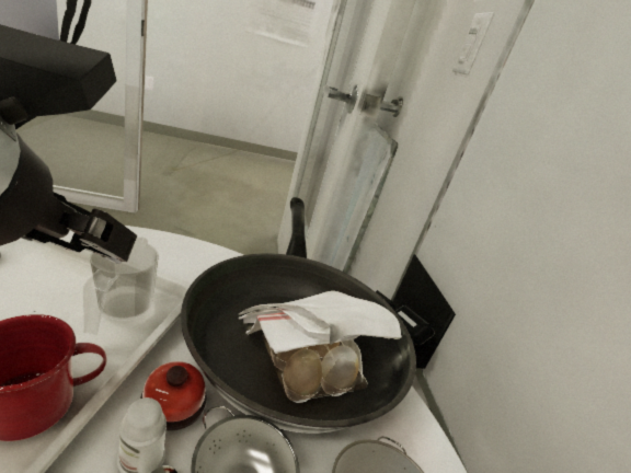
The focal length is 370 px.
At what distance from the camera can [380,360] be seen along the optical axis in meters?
0.54

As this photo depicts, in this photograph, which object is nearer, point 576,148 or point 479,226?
point 576,148

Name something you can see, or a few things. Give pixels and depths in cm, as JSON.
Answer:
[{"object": "white shaker", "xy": [151, 437], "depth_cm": 31.0}, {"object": "transparent container", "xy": [106, 283], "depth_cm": 41.5}, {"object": "red mug", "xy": [3, 388], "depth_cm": 27.5}, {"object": "white cloth", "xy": [330, 324], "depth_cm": 39.5}]

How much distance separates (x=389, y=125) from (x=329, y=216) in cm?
35.0

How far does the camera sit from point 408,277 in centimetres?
89.5

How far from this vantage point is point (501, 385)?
22.79 inches

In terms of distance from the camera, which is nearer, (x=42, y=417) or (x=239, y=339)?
(x=42, y=417)

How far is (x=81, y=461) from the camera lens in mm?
323

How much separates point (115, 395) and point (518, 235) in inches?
23.44

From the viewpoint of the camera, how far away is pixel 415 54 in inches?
43.93

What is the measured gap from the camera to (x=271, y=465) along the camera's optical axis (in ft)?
1.18

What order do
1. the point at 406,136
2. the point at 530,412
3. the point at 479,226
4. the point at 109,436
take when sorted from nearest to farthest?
the point at 109,436, the point at 530,412, the point at 479,226, the point at 406,136

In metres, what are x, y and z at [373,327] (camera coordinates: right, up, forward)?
(0.066, -0.108, 0.444)

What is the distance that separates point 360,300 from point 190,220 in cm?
189.2

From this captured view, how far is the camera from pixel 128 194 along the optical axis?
2.05 meters

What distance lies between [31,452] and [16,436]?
0.78 inches

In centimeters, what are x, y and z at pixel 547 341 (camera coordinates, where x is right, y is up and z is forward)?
(30.2, -13.8, 51.9)

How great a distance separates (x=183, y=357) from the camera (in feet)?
1.50
